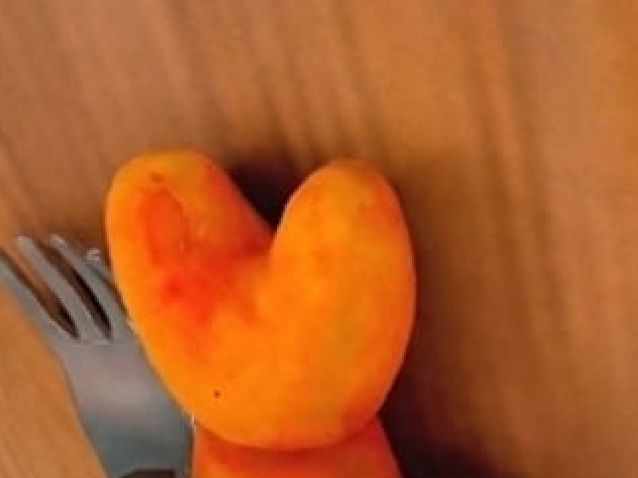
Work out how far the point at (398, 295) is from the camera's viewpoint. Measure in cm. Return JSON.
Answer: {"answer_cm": 6.1}
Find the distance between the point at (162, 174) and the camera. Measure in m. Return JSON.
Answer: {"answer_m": 0.067}
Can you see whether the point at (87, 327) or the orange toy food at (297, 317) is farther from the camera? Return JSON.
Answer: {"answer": "point at (87, 327)"}
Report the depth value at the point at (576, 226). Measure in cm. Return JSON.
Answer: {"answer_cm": 6.4}
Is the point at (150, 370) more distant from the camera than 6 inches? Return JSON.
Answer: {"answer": false}
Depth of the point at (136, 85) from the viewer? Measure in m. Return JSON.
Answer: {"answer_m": 0.082}
